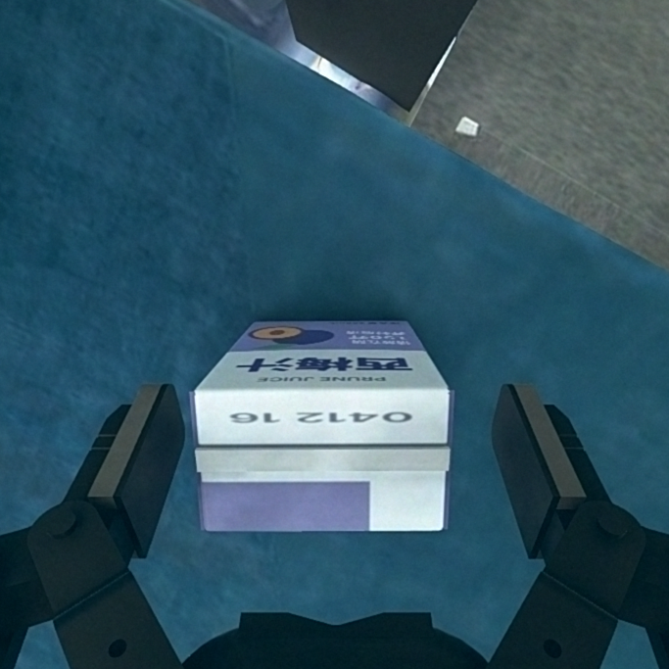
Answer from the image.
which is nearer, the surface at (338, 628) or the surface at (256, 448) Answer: The surface at (338, 628)
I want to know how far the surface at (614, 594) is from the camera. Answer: 3.2 inches
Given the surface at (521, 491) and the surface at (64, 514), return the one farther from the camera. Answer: The surface at (521, 491)
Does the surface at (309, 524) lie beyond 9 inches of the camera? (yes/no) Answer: No
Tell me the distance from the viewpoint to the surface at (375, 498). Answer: 4.9 inches
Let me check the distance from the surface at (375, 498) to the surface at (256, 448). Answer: 1.3 inches
